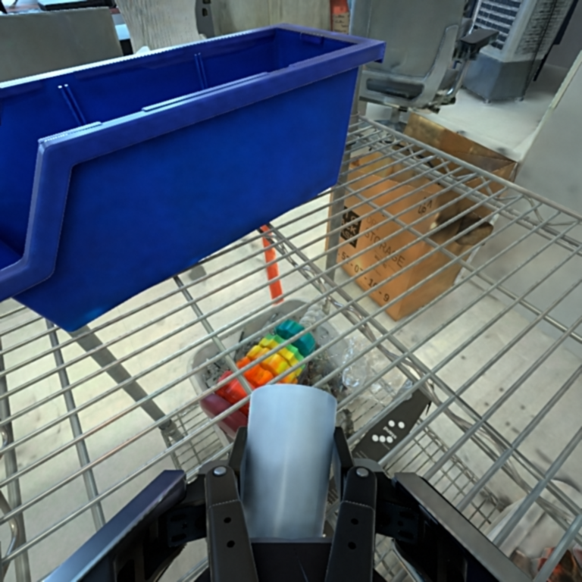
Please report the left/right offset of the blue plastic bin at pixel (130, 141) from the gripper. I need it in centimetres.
Best guess: 9 centimeters left.

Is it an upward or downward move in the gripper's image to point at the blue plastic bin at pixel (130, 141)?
Head up to aim at the blue plastic bin at pixel (130, 141).

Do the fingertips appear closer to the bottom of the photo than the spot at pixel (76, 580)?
No.

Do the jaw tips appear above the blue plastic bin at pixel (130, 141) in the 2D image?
No.

